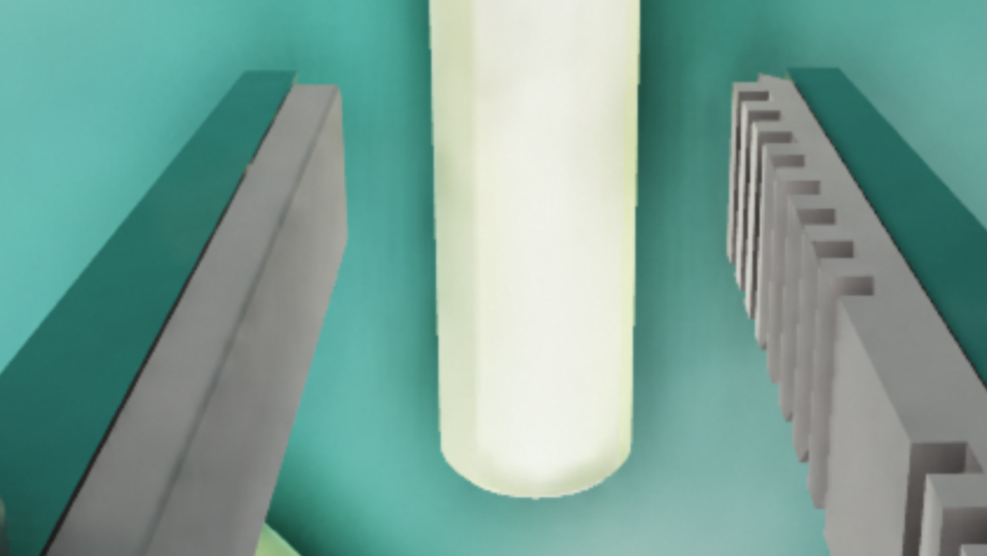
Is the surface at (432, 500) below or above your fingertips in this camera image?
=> below
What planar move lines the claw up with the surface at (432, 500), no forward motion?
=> left by 0.9 cm, down by 3.5 cm
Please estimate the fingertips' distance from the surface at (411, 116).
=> roughly 1.6 cm
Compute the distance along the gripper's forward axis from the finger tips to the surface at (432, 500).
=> roughly 1.3 cm
